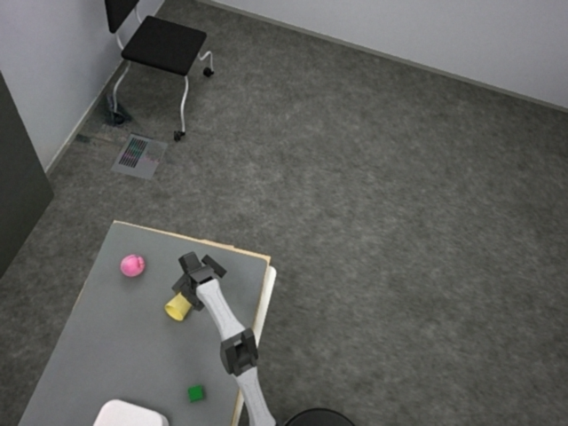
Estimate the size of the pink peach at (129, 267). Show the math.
Real size ≈ 7.8 cm
Endpoints: (124, 273), (140, 257)
Size in the image = √((140 − 124)² + (273 − 257)²) = 23 px
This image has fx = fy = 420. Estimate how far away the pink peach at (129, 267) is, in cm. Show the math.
Distance = focal length × real size / size in the image = 420 × 7.8 / 23 = 142.4 cm
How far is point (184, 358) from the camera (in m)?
1.428
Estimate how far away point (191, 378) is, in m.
1.397
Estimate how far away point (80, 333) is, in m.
1.406
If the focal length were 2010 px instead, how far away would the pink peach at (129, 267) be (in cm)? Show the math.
Distance = focal length × real size / size in the image = 2010 × 7.8 / 23 = 681.7 cm
